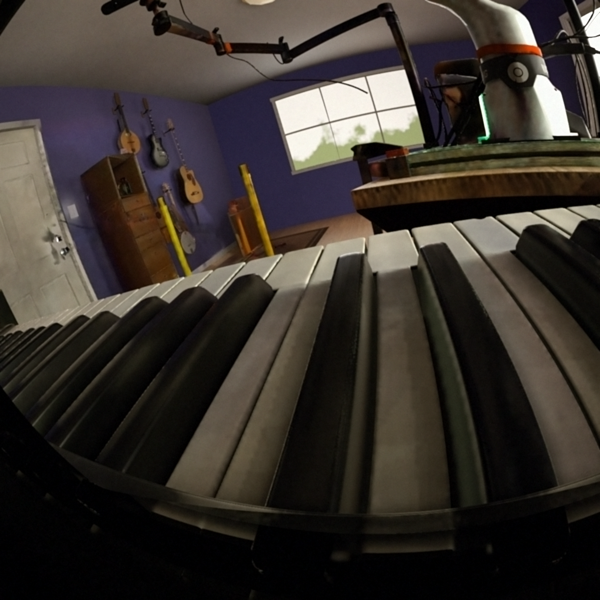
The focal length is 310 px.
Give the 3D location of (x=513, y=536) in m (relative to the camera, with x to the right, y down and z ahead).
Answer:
(0.023, 0.026, 0.021)

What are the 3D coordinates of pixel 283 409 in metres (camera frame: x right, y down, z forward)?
(-0.004, 0.024, 0.065)

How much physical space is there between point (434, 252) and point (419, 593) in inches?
3.44

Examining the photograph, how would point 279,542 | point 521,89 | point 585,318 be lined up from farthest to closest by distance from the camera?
point 521,89, point 585,318, point 279,542

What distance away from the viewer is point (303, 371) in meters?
0.07

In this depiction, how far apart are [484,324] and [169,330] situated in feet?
0.32

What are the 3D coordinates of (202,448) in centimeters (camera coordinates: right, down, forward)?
(-2.1, 3.2, 5.9)

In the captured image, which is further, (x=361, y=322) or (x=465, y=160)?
(x=465, y=160)

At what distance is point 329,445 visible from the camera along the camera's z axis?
4.0 cm

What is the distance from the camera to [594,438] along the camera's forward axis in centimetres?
3.1

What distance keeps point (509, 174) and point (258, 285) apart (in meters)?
0.38

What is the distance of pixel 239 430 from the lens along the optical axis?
6.2 cm

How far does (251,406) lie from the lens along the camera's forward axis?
0.07 metres

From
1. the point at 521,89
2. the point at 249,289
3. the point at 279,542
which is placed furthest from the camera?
the point at 521,89

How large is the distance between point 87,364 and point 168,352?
0.109 ft

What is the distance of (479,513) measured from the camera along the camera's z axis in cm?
1.4

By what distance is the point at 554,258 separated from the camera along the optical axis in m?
0.07

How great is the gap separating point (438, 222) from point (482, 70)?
287mm

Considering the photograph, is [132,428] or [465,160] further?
[465,160]

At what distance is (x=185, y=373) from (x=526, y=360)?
0.258ft

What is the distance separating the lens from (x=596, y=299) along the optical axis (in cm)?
4.8

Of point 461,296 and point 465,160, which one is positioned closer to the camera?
point 461,296

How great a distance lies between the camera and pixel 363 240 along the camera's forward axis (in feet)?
0.50
